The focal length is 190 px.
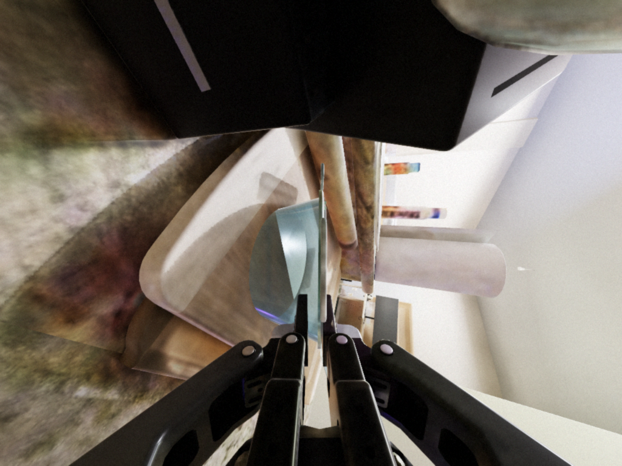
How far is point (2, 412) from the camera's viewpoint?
73 millimetres

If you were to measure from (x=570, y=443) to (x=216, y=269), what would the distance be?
2.00 m

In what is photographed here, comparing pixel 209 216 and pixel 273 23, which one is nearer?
pixel 273 23

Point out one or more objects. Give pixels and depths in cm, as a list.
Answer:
- paper towel roll [416, 256]: 48.1 cm
- spice bottle [407, 168]: 60.5 cm

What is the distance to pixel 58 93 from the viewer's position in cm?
8.1

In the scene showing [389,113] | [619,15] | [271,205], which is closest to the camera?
[619,15]

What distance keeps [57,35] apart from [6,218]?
0.261ft

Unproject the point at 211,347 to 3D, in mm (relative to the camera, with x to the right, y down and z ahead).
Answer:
(-77, 88, 144)

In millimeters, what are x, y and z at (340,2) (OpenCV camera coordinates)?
(11, -90, 72)

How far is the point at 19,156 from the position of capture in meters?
0.07

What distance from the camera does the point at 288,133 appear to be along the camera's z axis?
0.20 m

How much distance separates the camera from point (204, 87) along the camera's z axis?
0.288 feet

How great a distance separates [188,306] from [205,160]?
10.7 cm

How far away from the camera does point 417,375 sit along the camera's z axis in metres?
0.07

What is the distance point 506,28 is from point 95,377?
0.629 ft

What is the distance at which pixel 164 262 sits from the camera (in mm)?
93

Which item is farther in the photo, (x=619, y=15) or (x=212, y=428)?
(x=212, y=428)

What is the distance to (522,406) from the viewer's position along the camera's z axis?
1109 mm
